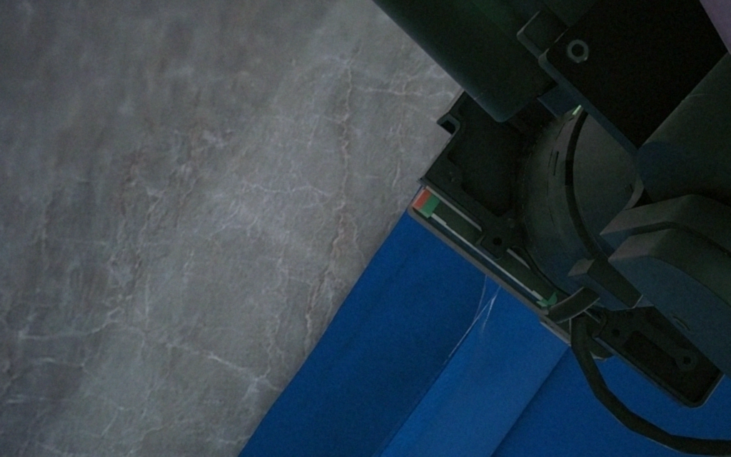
What is the depth value of point [501, 37]? 31.1cm
Can you tell how far point [460, 416] is from the camera? 52.5cm
Find the depth of point [729, 245]. 24.3cm
What is the depth value of point [157, 188]? 62.7cm
What's the 3D distance point [161, 283] to point [501, 37]? 32.9cm
Camera distance of point [136, 163]? 63.1cm
How far is point [136, 163] from point [154, 300]? 5.8cm
